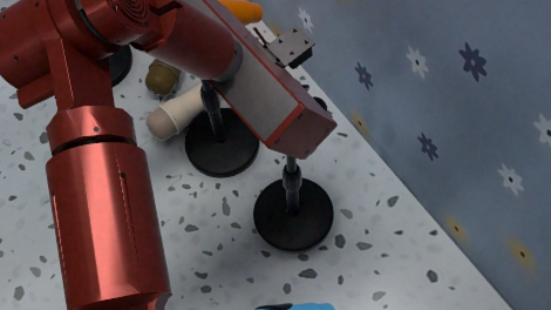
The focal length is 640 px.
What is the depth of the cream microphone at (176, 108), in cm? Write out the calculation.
Real size ~ 4.7 cm
Endpoints: (170, 98), (186, 126)
Size in pixels = sqrt((186 - 170)**2 + (126 - 98)**2) = 32 px
Distance from the camera = focal length * real size / size in pixels = 640 * 4.7 / 32 = 94.0 cm
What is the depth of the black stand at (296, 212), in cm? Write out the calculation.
Real size ~ 11.2 cm
Endpoints: (263, 189), (328, 234)
Size in pixels = sqrt((328 - 263)**2 + (234 - 189)**2) = 79 px
Distance from the camera = focal length * real size / size in pixels = 640 * 11.2 / 79 = 90.7 cm
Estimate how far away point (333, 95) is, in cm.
97.5
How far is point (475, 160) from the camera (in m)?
0.731
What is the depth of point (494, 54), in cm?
59.9
